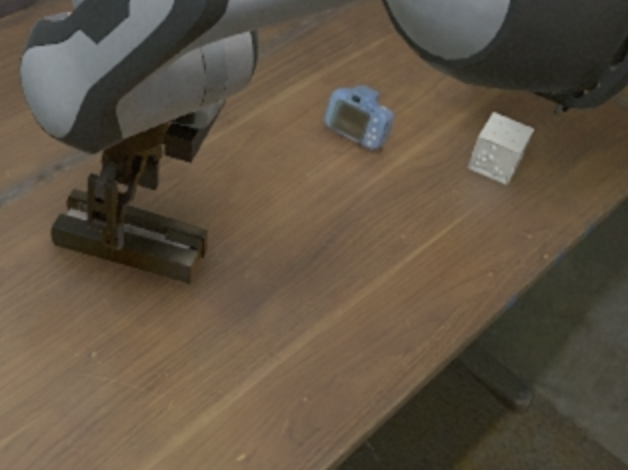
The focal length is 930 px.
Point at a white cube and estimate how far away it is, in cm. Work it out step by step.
Position in the image: (495, 153)
Opposite edges: (488, 175), (511, 120)
Span in pixels = sqrt((511 - 488)^2 + (175 - 120)^2) = 60 px
Physical span ≈ 7.2 cm
Depth = focal length * physical span / span in pixels = 930 * 7.2 / 60 = 111.6 cm
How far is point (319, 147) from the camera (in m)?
1.132
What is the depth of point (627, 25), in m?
0.317
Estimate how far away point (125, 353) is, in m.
0.907
